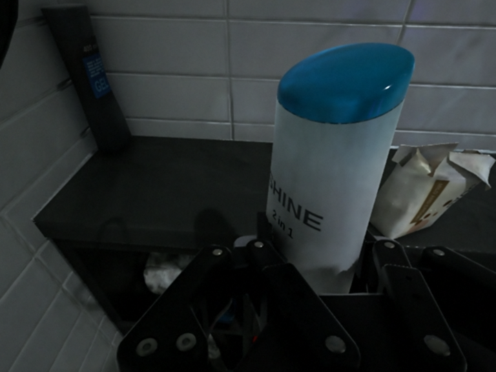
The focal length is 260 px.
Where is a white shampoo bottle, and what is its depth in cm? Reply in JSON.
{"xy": [325, 228], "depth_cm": 11.0}
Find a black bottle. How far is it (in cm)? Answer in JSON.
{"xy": [66, 19], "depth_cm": 31.2}
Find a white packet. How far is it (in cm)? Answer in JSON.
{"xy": [435, 190], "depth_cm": 25.7}
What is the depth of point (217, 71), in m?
0.390
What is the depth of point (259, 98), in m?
0.413
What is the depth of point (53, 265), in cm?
35.6
